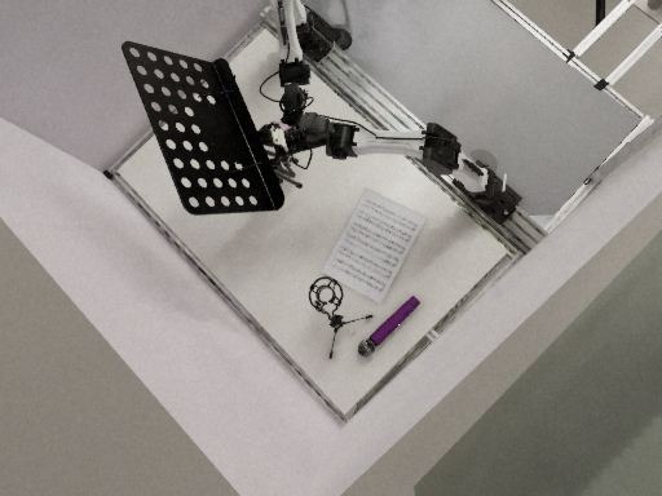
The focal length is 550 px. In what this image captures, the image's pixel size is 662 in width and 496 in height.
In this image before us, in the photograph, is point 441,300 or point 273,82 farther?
point 273,82

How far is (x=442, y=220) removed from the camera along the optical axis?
1.705m

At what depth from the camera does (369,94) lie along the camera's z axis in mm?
1790

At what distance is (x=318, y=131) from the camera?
130.7 centimetres

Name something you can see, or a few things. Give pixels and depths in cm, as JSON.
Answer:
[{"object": "black music stand", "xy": [234, 138], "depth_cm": 125.0}, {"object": "black microphone tripod stand", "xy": [338, 323], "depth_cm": 150.1}, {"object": "purple glitter microphone", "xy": [384, 328], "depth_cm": 163.4}, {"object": "sheet music page", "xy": [374, 249], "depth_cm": 171.0}]

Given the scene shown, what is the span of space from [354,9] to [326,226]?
0.751m

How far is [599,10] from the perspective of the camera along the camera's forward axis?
7.978 feet

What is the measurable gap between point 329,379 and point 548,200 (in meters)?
0.868

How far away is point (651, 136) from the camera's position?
51.02 inches

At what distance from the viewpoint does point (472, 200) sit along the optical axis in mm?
1687

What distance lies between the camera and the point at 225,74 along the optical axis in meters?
1.303

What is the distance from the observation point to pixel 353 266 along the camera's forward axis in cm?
170.9

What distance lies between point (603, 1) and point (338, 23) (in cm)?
136.1

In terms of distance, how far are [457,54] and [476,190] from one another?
0.531 metres

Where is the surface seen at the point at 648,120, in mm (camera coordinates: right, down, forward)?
(981, -394, 1692)

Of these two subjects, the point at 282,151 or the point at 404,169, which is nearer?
the point at 282,151

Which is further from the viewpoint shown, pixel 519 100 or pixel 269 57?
pixel 269 57

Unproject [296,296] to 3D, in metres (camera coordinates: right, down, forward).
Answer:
(-0.108, 0.152, 1.720)
